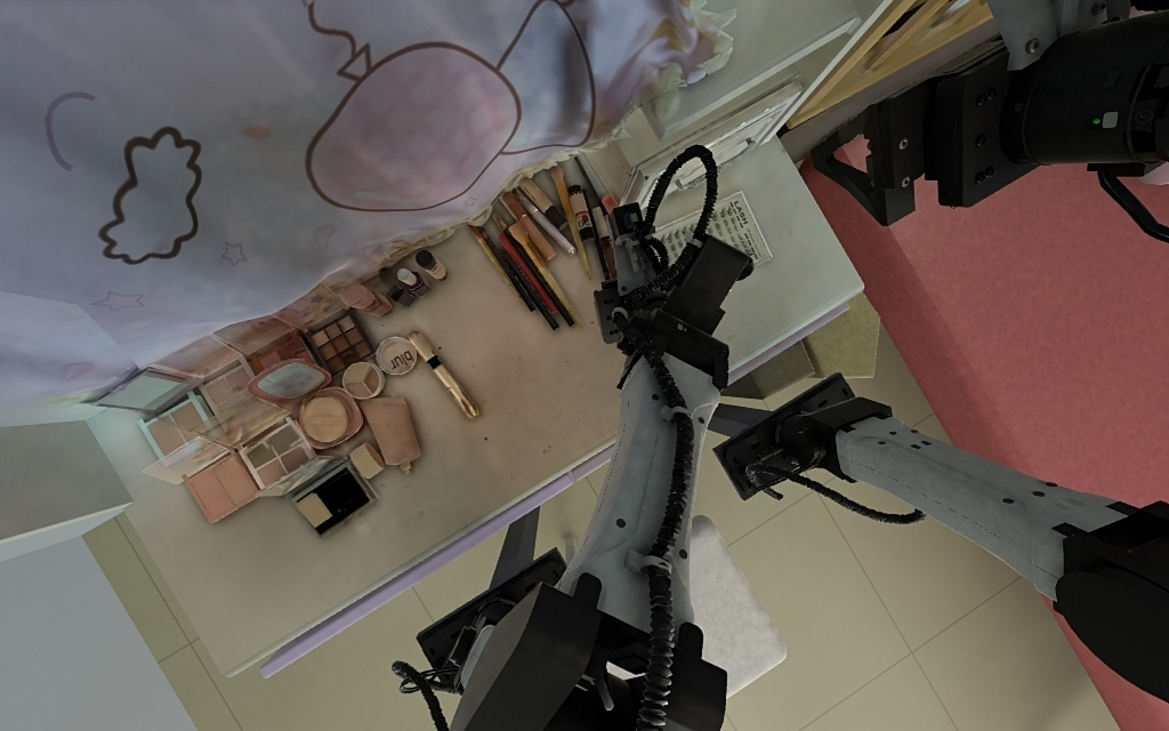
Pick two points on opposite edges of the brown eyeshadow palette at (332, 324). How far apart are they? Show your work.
Physical size ~ 6.8 cm
Endpoints: (311, 345), (350, 308)
Size in pixels = sqrt((350 - 311)**2 + (345 - 308)**2) = 54 px
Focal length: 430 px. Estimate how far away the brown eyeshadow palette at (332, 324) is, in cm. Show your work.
Distance = focal length * physical size / size in pixels = 430 * 6.8 / 54 = 54.1 cm
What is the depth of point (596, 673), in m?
0.180
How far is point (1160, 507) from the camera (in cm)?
25.3
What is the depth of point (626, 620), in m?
0.189
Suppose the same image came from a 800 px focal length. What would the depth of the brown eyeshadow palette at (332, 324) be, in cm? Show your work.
Distance = focal length * physical size / size in pixels = 800 * 6.8 / 54 = 100.7 cm
